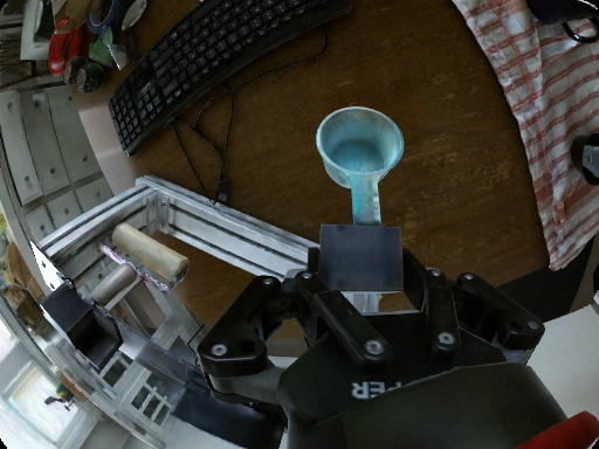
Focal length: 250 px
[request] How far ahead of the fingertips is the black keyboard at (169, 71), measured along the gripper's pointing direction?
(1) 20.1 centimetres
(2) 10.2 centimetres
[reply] 1
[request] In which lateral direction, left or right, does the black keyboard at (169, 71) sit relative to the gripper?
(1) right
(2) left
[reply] 2
